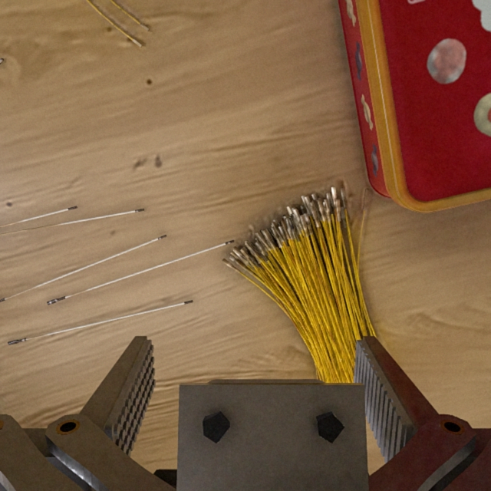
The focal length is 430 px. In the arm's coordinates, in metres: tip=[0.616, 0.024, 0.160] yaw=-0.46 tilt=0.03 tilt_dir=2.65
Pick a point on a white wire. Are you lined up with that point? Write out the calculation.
White wire: at (50, 302)
Going straight down, the gripper lands at: (256, 276)
Error right in the picture ≈ -0.139 m
Error up in the picture ≈ -0.020 m
Picture right, in the arm's axes = (cos(yaw), sin(yaw)) = (cos(-0.46), sin(-0.46)) = (0.896, -0.444)
Picture up, in the arm's axes = (-sin(yaw), cos(yaw)) = (0.444, 0.896)
Move = error right * picture right + error up * picture up = -0.139 * (0.896, -0.444) + (-0.020) * (0.444, 0.896) = (-0.133, 0.044) m
Target = tip + move = (0.616, 0.024) + (-0.133, 0.044) = (0.483, 0.068) m
Length of the move = sqrt((-0.133)^2 + 0.044^2) = 0.140 m
Lined up (within 0.02 m)? 0.140 >= 0.02, so no
